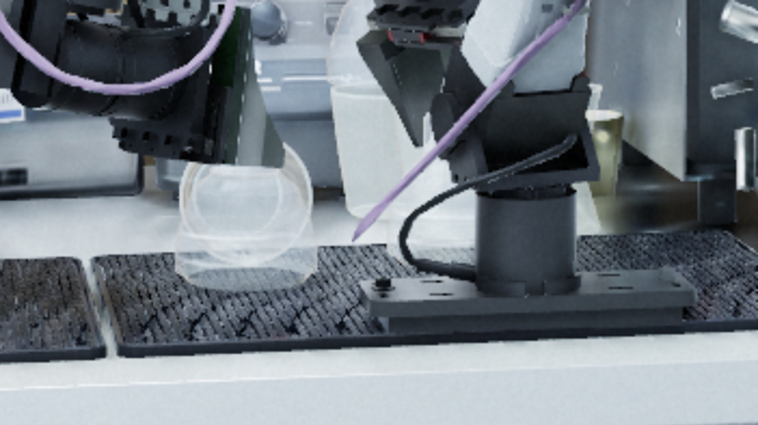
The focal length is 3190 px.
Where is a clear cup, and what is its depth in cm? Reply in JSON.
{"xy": [245, 242], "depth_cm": 205.4}
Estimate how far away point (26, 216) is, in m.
2.410
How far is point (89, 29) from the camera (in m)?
1.949
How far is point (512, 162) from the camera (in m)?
1.950
